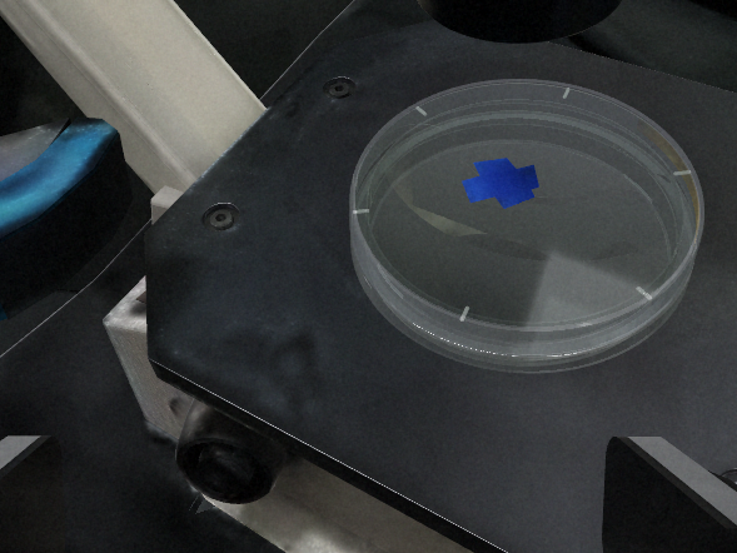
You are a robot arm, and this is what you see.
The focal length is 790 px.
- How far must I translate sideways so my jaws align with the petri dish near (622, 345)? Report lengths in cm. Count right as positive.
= +7.2
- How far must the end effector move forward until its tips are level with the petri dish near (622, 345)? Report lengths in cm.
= 6.9
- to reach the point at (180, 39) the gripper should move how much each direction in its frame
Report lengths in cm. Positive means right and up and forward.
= [-5.1, +9.9, +15.1]
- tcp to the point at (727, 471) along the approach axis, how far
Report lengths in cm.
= 5.2
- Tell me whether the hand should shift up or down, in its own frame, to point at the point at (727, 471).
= down
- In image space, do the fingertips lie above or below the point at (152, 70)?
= below
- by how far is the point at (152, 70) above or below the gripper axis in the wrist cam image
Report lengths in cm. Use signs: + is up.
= +8.8
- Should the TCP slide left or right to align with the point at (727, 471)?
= right
